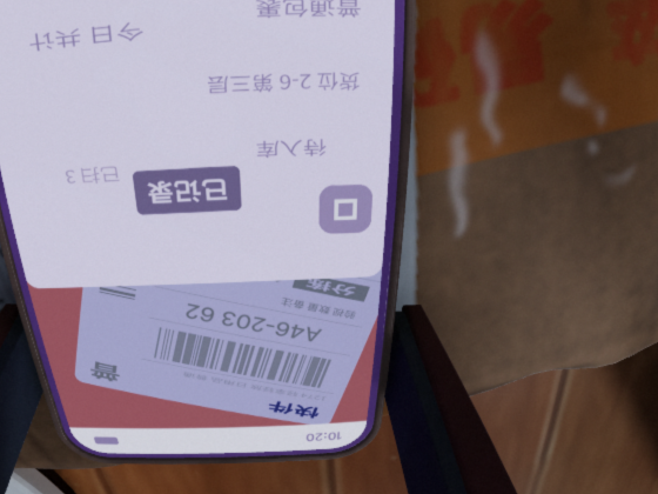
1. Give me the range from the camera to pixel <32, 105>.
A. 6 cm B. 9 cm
B
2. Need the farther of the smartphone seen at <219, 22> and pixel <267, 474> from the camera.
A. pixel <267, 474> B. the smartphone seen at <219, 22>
A
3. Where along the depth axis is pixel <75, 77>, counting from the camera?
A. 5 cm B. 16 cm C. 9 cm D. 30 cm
C
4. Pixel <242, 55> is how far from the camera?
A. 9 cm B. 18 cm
A
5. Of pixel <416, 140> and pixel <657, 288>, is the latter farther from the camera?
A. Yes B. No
A
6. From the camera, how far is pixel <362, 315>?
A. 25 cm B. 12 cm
B
